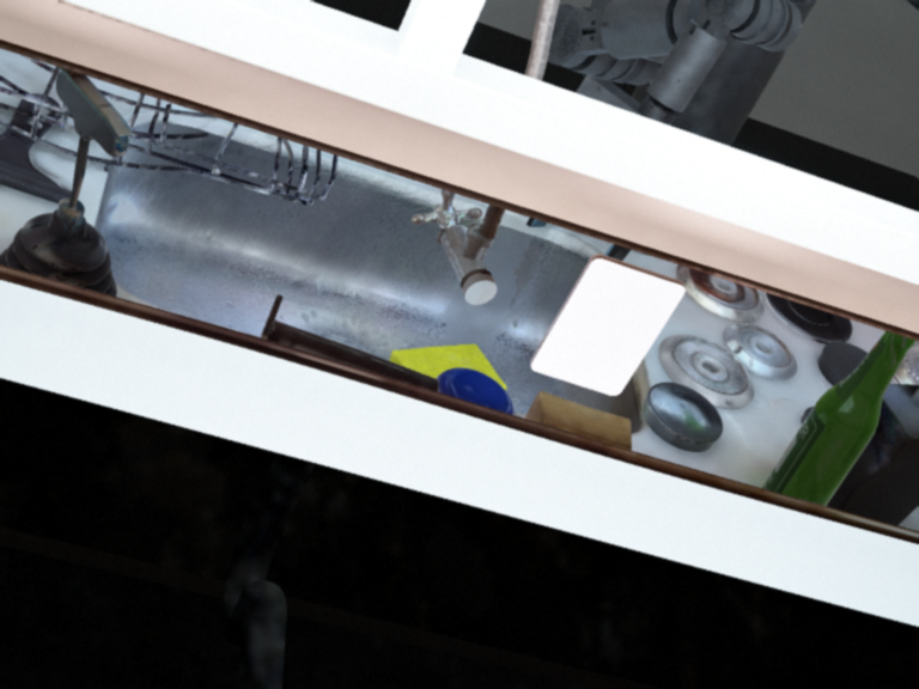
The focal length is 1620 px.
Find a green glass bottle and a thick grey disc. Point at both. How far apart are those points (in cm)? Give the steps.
Green glass bottle: pixel (847, 430), depth ≈ 146.3 cm
Thick grey disc: pixel (676, 414), depth ≈ 158.4 cm
Gap across the image ≈ 13.8 cm
Depth gap = 158.4 - 146.3 = 12.1 cm
Total distance = sqrt(gap across the image^2 + depth gap^2) = sqrt(13.8^2 + 12.1^2) = 18.4 cm
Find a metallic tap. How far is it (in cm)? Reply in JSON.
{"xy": [457, 238], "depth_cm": 130.3}
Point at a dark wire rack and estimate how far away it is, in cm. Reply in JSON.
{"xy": [176, 168], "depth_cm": 158.2}
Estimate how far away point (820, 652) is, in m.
2.368
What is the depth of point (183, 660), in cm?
210.2
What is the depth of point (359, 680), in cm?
219.3
